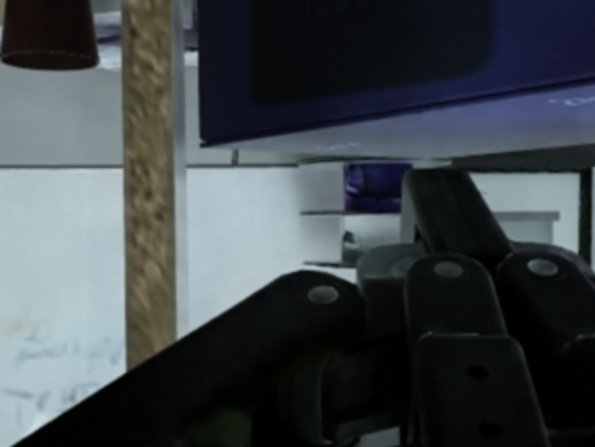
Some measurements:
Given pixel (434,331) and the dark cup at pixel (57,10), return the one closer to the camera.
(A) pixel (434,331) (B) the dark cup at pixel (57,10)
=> A
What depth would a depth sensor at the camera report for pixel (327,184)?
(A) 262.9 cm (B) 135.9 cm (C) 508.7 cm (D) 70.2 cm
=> B
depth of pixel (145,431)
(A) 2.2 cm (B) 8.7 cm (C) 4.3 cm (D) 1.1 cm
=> B
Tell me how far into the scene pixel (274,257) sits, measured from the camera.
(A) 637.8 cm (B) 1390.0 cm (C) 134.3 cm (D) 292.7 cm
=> C
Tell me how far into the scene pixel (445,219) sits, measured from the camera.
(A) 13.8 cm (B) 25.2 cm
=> A
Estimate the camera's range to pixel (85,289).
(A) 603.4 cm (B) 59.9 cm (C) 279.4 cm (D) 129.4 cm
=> D
